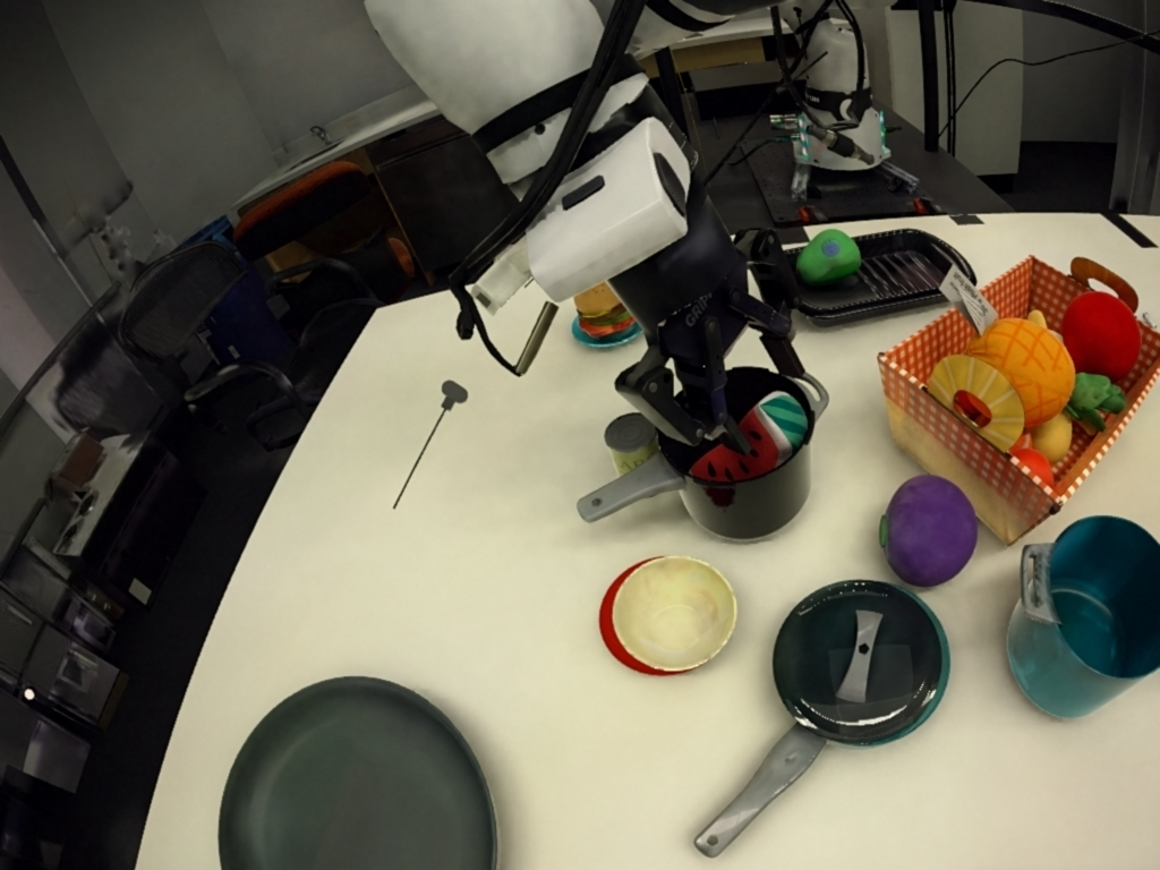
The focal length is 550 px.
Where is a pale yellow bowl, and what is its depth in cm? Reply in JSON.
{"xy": [689, 591], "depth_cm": 37.8}
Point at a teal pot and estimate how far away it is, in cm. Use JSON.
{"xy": [1075, 628], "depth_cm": 26.3}
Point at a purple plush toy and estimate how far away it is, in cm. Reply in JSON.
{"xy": [914, 535], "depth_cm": 31.1}
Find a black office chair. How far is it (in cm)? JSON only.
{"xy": [305, 387], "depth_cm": 138.6}
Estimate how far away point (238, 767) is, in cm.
33.2
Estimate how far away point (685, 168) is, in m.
0.22
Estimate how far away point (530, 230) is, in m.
0.22
